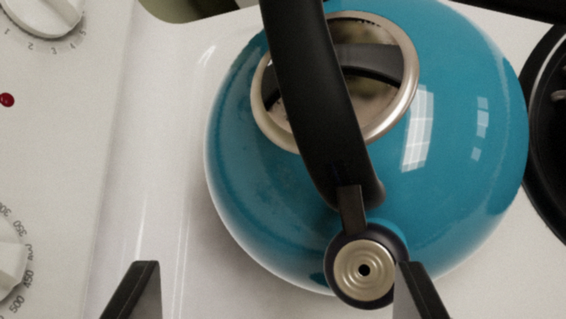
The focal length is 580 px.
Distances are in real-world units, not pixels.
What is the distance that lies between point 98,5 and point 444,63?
231 mm

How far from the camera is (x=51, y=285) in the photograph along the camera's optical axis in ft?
1.01

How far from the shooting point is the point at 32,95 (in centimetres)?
33.3

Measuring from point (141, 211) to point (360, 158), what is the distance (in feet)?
0.88

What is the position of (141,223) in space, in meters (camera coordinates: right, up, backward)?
(-0.113, -0.051, -0.466)

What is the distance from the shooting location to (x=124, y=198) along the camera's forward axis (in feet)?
1.53

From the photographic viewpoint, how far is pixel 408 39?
31.3 cm

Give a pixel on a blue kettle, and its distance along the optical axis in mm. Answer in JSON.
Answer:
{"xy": [406, 209], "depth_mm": 292}

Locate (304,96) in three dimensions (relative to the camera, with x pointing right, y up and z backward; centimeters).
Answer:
(0.9, 2.6, -23.9)

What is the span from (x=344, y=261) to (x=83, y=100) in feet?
0.65

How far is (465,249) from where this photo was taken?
31.3cm

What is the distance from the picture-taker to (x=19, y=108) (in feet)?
1.06

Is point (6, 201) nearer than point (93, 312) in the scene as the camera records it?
Yes

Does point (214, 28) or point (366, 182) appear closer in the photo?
point (366, 182)

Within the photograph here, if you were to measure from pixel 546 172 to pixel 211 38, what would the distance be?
0.31m

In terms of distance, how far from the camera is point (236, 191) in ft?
1.08

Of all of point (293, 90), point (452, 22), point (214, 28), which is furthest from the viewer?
point (214, 28)

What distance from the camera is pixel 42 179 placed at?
32.2 centimetres
